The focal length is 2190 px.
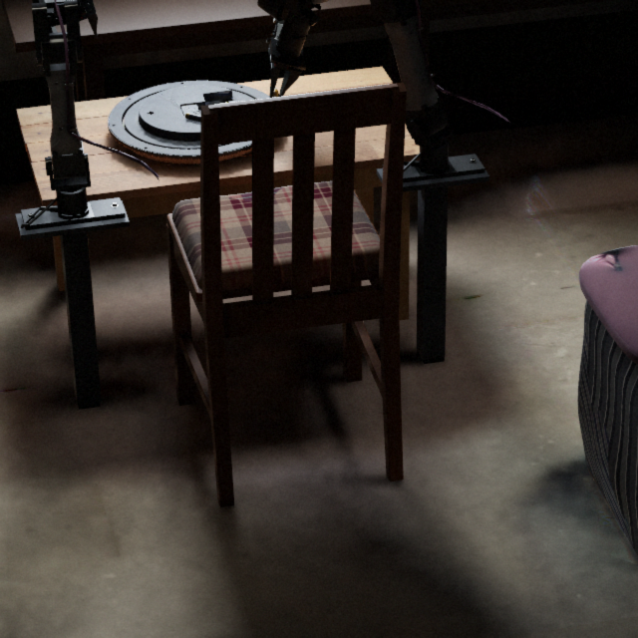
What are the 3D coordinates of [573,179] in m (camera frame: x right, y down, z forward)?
(0.662, -0.361, 5.696)

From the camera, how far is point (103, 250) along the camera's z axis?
5384 mm

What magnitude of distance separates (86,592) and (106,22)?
63.87 inches

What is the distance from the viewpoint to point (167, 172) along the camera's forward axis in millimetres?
4762

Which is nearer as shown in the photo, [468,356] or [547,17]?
[468,356]

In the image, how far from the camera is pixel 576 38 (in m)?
5.868

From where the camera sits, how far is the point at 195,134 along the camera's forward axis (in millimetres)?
4804

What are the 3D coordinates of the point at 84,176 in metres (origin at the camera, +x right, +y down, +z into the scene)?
(-0.486, -0.294, 4.541)

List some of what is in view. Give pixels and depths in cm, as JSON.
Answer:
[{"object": "wooden chair", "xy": [229, 320], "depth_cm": 429.6}]

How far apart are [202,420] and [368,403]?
36.4 cm

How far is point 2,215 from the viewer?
5.543 m

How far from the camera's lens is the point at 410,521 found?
4.411 meters

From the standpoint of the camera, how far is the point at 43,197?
467.2 centimetres

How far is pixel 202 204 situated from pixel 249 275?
0.800 feet

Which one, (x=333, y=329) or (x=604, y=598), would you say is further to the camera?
(x=333, y=329)

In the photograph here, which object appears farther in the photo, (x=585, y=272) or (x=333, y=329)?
(x=333, y=329)

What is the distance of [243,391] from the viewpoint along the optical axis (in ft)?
15.853

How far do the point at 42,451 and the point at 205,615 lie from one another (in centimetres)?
66.8
